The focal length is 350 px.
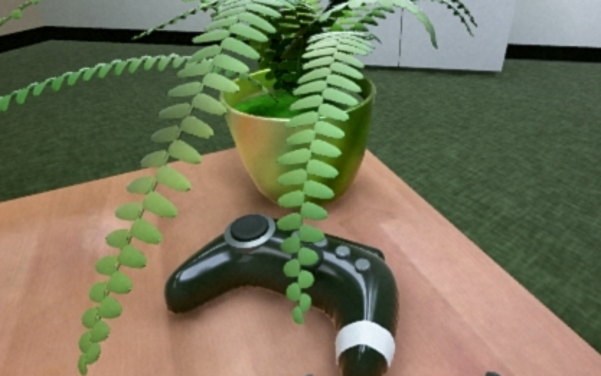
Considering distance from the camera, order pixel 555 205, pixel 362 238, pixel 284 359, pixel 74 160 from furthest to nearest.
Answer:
1. pixel 74 160
2. pixel 555 205
3. pixel 362 238
4. pixel 284 359

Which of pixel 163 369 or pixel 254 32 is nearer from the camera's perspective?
pixel 254 32

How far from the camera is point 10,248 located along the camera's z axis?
0.344 metres

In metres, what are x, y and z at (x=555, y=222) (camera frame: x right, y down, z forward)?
(0.732, 0.100, 0.907)

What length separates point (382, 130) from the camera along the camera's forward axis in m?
1.454

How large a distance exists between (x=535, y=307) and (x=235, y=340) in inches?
8.05

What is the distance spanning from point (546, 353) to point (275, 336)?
0.563ft

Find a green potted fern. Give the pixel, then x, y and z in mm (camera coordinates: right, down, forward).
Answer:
(310, 169), at (6, -8, 149)

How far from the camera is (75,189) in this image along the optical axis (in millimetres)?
411

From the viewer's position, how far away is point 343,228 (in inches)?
12.47

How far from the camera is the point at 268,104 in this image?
12.48 inches

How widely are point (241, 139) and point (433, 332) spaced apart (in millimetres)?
204

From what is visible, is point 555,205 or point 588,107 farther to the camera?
point 588,107

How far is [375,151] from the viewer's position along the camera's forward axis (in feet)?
4.309

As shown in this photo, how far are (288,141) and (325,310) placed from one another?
5.17 inches

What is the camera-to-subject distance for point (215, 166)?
1.392 feet

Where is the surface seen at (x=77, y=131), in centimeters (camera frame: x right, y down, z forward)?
(-90.4, -24.4, 165.5)

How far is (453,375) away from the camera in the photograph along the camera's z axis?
0.667 ft
